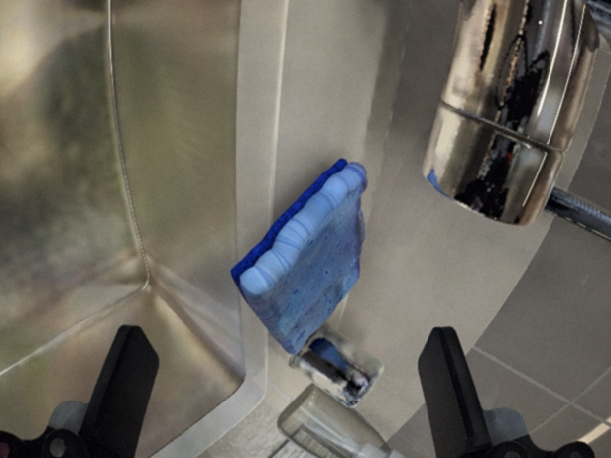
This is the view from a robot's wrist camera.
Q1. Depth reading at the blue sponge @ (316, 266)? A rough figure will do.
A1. 0.14 meters

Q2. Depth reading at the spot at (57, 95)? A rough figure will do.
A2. 0.16 meters

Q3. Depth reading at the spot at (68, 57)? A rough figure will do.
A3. 0.15 meters

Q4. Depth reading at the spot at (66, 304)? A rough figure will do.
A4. 0.22 meters

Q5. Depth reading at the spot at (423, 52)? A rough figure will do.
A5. 0.14 meters

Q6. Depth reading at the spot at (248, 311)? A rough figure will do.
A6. 0.17 meters

